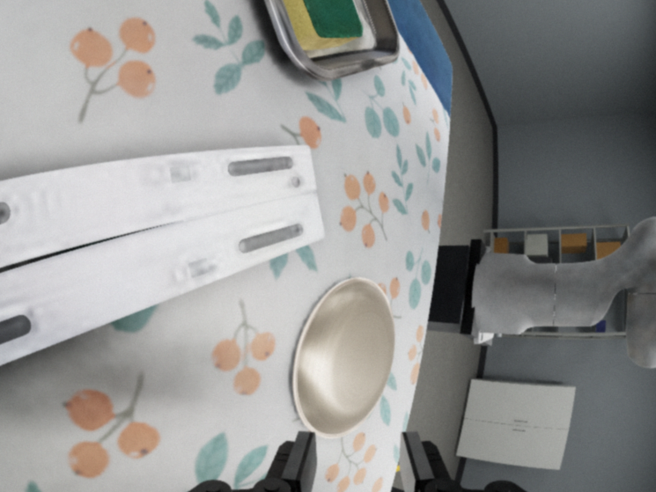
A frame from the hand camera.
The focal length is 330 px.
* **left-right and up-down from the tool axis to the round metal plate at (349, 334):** 0.7 centimetres to the left, then 2.5 centimetres up
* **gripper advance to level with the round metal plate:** 11.6 centimetres
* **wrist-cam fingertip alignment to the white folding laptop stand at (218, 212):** 6.5 centimetres to the left, then 10.5 centimetres up
